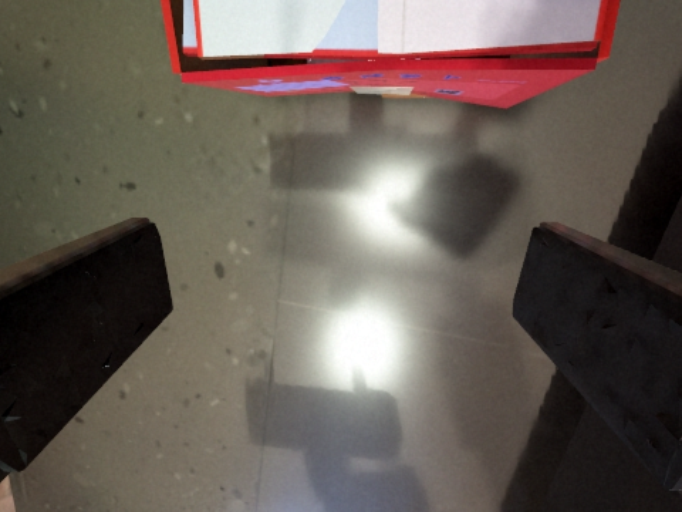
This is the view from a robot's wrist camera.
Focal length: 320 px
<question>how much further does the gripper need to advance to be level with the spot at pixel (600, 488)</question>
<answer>9.6 cm</answer>
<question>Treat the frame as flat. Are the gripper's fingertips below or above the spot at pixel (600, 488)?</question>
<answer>above</answer>
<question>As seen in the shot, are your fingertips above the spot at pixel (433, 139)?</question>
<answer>no</answer>
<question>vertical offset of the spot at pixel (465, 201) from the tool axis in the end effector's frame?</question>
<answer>down by 3.2 cm</answer>
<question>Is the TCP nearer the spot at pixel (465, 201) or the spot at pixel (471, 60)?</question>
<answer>the spot at pixel (471, 60)</answer>
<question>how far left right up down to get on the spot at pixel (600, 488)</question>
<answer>right by 19.9 cm and down by 22.4 cm</answer>
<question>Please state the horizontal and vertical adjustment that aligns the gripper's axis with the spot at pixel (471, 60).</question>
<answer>right by 6.4 cm and up by 6.4 cm</answer>
